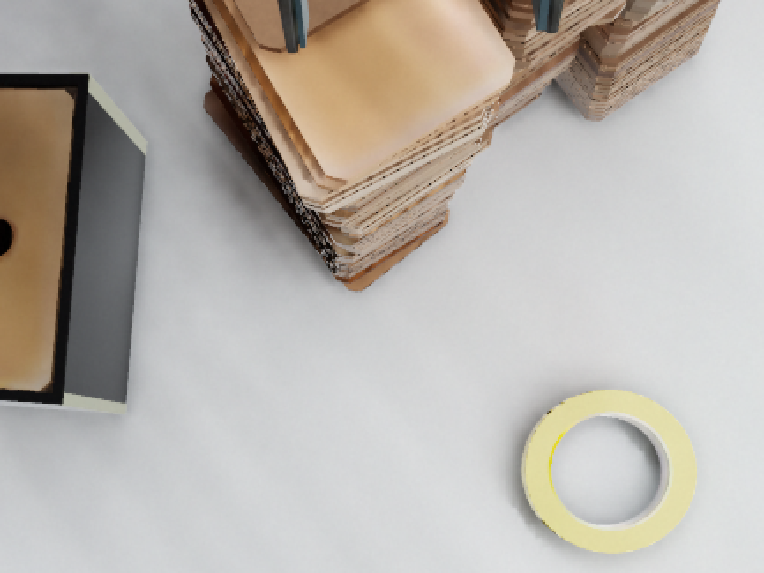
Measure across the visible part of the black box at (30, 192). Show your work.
Physical size ≈ 21.3 cm
Opposite edges: (14, 405), (40, 74)
Apparent size = √((40 − 14)² + (405 − 74)²) = 332 px
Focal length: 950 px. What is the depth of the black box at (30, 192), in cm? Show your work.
Depth = focal length × physical size / apparent size = 950 × 21.3 / 332 = 60.9 cm
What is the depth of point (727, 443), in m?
0.649
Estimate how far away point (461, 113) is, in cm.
40.5
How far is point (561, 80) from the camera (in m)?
0.669
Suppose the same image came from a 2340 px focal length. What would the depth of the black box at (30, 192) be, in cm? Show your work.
Depth = focal length × physical size / apparent size = 2340 × 21.3 / 332 = 150.1 cm
